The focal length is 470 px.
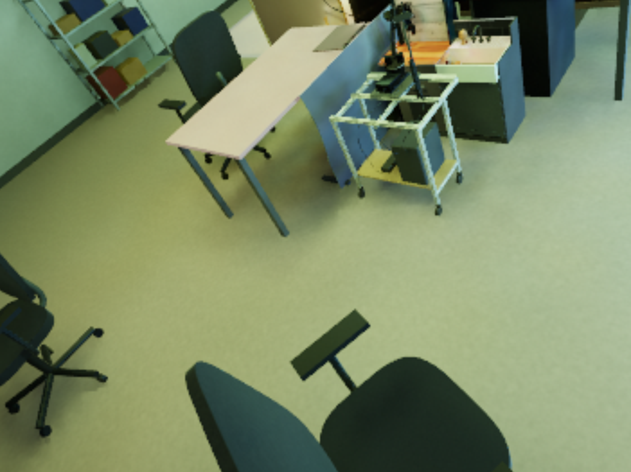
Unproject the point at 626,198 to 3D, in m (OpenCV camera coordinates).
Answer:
(1.465, -0.179, 2.205)

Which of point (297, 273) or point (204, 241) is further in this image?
point (204, 241)

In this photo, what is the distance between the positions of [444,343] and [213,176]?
2350 mm

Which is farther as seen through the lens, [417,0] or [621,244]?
[417,0]

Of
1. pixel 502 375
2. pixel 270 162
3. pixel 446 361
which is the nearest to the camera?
pixel 502 375

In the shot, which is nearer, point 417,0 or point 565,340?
point 565,340

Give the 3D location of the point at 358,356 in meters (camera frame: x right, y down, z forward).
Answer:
(0.197, 0.551, 2.173)

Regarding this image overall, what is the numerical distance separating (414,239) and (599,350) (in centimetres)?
99.0

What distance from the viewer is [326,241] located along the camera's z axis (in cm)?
275.1

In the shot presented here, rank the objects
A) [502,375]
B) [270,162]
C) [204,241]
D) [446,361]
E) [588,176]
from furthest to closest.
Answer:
[270,162] → [204,241] → [588,176] → [446,361] → [502,375]

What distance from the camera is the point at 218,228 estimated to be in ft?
10.568

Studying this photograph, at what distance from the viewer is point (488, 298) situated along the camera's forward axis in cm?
212.4

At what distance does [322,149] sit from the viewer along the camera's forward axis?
133.91 inches

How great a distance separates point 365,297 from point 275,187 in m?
1.247

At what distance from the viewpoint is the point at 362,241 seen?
2645mm

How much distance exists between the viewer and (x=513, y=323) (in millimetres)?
2004

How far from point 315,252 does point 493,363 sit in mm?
1158

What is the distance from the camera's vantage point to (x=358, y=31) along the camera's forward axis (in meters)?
2.847

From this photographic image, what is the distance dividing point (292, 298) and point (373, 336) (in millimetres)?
537

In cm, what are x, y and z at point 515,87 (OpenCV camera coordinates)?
(112.4, -84.2, 261.0)

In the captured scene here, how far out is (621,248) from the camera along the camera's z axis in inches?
80.69

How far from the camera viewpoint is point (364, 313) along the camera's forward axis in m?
2.319

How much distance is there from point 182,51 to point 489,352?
2419mm
